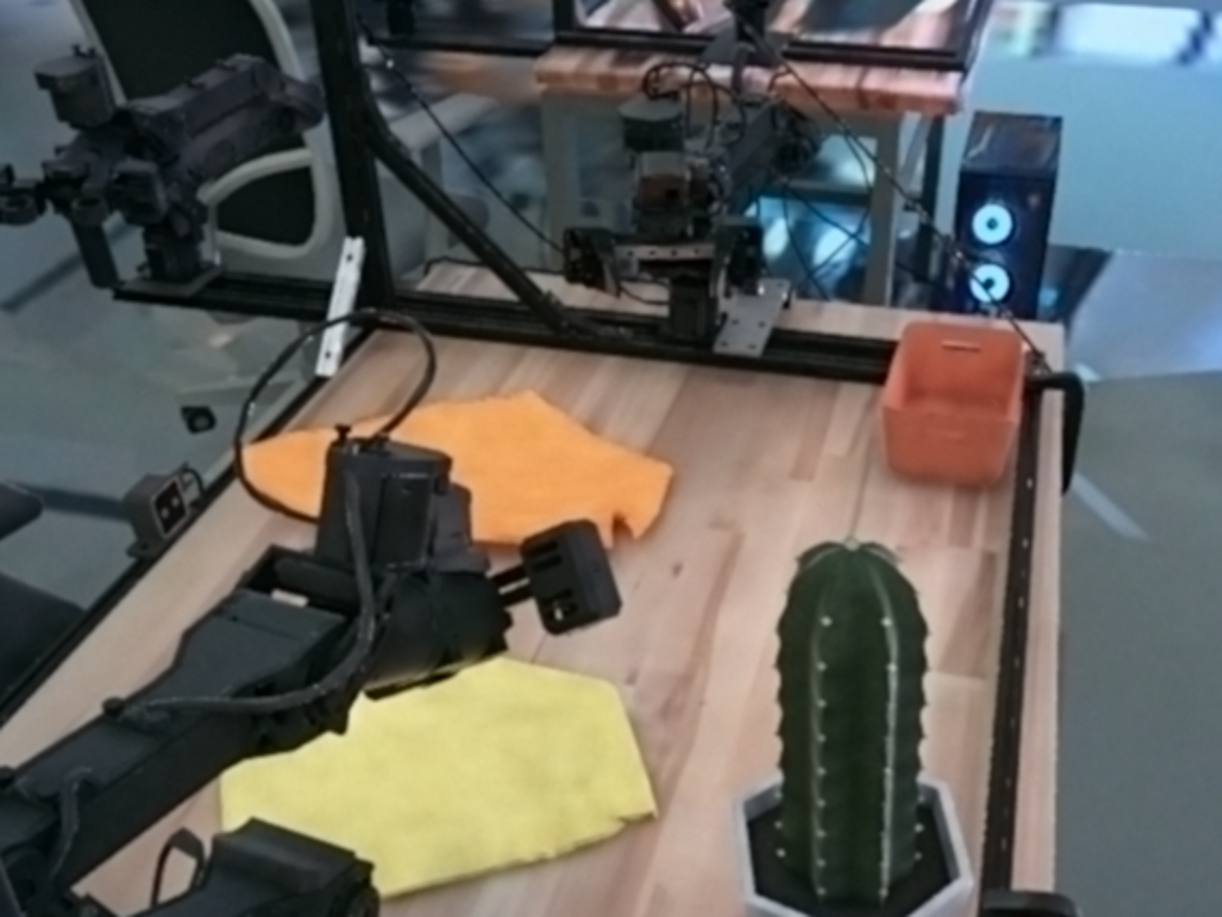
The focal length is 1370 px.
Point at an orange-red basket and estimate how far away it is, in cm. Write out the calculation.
Location: (978, 413)
Endpoints: (882, 393), (1017, 410)
Apparent size = √((1017 - 882)² + (410 - 393)²) = 136 px
Real size ≈ 13.6 cm
Distance = focal length · real size / apparent size = 1370 · 13.6 / 136 = 137.0 cm
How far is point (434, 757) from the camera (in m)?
0.977
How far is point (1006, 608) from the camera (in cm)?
109.8
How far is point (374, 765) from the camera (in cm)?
97.2
